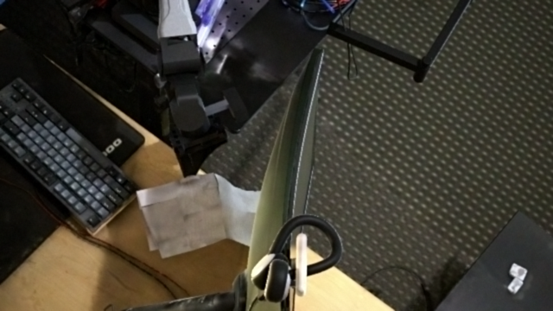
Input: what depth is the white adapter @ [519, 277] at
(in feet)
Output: 8.0
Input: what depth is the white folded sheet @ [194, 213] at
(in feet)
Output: 6.6
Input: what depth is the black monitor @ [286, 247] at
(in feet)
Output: 5.2
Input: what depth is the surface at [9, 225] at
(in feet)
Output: 6.8
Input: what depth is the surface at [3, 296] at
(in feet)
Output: 6.6
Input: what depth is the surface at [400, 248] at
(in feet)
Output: 9.7
